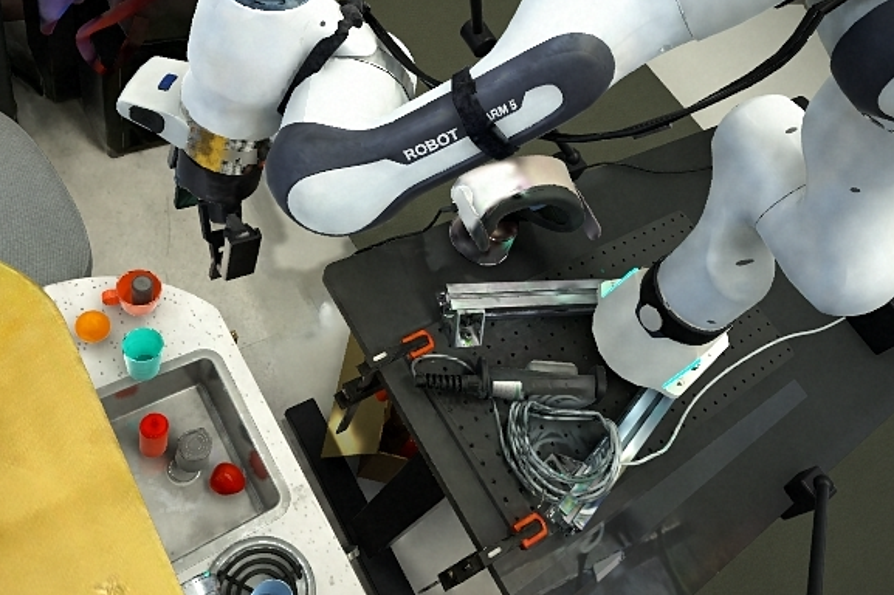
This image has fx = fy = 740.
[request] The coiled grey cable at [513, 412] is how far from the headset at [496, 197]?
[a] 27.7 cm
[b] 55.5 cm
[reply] [a] 27.7 cm
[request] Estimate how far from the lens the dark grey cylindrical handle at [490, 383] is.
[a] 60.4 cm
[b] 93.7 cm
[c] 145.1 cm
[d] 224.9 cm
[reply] [b] 93.7 cm
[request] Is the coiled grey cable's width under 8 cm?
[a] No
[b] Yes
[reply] [a] No
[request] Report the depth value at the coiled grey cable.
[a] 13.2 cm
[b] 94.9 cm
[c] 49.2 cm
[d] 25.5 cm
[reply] [b] 94.9 cm
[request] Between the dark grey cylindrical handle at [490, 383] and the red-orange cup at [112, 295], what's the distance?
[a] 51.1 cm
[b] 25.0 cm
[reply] [a] 51.1 cm
